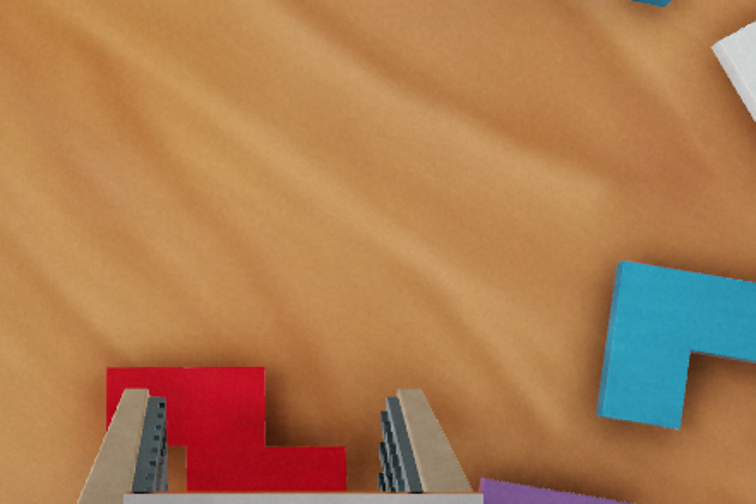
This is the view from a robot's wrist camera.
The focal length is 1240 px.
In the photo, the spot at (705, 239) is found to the right of the gripper.
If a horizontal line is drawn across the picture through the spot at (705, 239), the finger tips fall below it.
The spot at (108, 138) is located 69 millimeters from the end effector's fingertips.
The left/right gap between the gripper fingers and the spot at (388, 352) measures 23 millimeters right.
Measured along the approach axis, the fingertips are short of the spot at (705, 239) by 34 millimeters.
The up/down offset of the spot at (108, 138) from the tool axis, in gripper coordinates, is 45 millimeters up.
